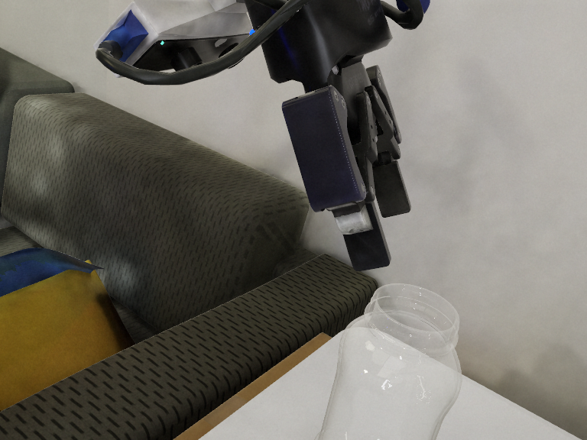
Camera distance of the clear glass jar seen at <407, 331>?
a) 72.9 centimetres b) 33.6 centimetres
-> b
Depth estimate for point <386, 169>, please.
a) 19.2 centimetres b) 73.7 centimetres c) 37.6 centimetres
-> c
Tell me: point <563, 312> or point <340, 213>, which is nearer the camera?
a) point <340, 213> b) point <563, 312>
-> a
Less than 50 centimetres between the lens and point <435, 198>?
a) Yes b) No
-> b
Between point <545, 245> and point <293, 224>, how much farther out is the latter?
a) 16.1 centimetres b) 10.6 centimetres
-> a
Could you check if point <276, 7> is closer to the camera than 16 centimetres?
a) Yes b) No
-> b
Length of the straight line joining point <340, 213> and the clear glass jar seen at <407, 331>?
a) 10.0 centimetres b) 21.2 centimetres
-> a
